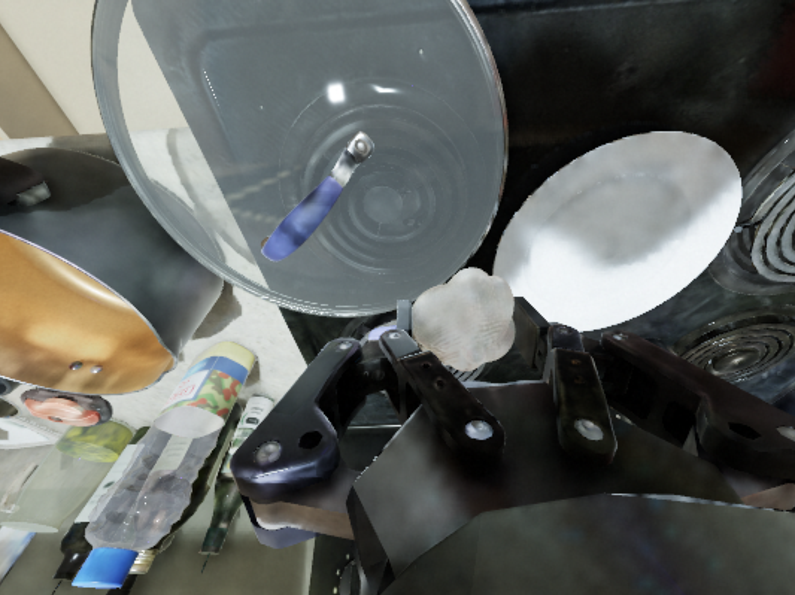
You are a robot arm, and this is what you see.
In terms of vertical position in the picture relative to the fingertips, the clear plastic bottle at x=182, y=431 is further down.
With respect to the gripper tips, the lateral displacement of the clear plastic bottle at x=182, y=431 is 30 cm left.
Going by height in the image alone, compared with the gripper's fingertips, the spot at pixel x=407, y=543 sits lower.
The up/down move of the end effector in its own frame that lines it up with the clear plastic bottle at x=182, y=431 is 21 cm down.
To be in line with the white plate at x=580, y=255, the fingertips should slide 16 cm right.
